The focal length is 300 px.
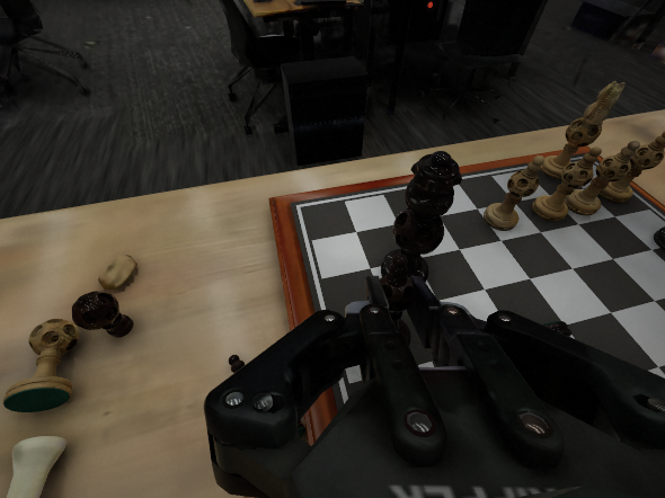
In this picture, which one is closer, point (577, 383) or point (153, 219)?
point (577, 383)

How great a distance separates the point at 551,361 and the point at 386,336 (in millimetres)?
57

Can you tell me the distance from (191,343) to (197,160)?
6.242 ft

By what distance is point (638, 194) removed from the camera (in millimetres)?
292

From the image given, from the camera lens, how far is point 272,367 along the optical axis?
0.292 feet

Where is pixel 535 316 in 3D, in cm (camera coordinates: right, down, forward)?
(14.7, 4.8, 21.5)

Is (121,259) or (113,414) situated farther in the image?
(121,259)

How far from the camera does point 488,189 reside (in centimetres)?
29.6

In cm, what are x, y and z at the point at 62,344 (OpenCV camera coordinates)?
(-18.7, 6.6, 21.0)

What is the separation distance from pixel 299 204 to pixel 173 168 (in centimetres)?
185.3

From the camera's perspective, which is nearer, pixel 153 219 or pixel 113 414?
pixel 113 414

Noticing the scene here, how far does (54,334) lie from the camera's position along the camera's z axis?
0.21 m

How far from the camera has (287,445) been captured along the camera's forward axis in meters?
0.07

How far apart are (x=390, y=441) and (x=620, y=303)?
0.25 meters

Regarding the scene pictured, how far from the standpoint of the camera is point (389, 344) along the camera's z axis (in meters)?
0.09

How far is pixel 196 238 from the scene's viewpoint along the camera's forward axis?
28.6 centimetres

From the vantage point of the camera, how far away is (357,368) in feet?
0.64

